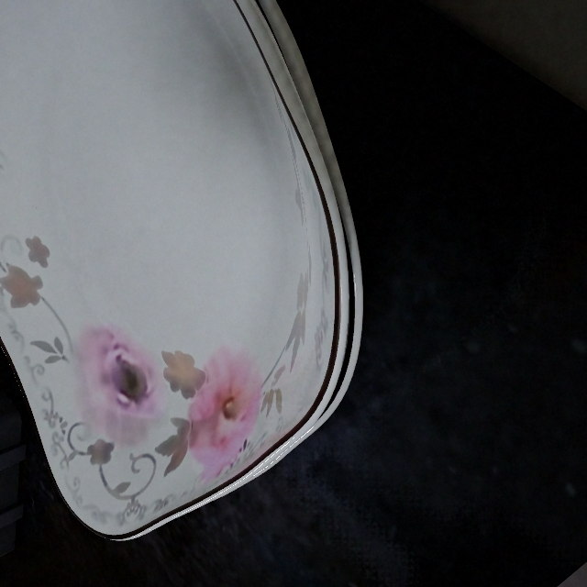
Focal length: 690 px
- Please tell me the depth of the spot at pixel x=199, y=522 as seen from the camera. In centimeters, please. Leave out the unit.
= 27.3
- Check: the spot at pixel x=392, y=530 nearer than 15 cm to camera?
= no
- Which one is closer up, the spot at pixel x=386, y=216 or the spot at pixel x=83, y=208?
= spot at pixel x=386, y=216
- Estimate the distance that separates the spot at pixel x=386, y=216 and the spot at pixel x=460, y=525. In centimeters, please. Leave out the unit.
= 8.4
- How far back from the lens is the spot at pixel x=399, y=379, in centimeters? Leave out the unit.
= 18.4
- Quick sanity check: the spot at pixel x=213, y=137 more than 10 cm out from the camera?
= yes
